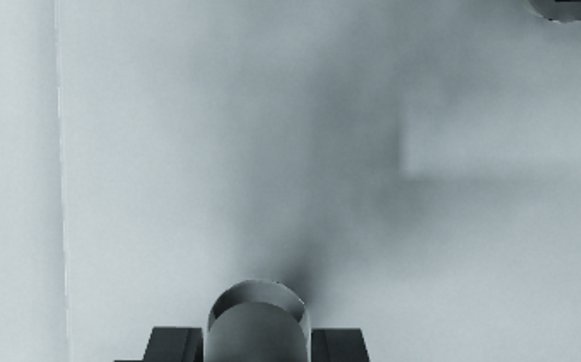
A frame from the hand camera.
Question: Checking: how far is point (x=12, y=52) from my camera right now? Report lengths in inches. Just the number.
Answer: 7.3

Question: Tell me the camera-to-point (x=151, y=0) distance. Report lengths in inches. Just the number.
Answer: 6.7

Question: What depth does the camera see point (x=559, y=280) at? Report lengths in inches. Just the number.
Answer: 7.3

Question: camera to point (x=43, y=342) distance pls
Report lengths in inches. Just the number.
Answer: 7.8

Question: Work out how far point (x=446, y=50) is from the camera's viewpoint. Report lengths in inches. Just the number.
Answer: 6.9

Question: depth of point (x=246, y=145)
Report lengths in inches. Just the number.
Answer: 7.0

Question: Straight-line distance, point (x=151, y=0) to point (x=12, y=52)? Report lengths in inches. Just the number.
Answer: 1.2

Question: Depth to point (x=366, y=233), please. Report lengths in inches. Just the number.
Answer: 7.1

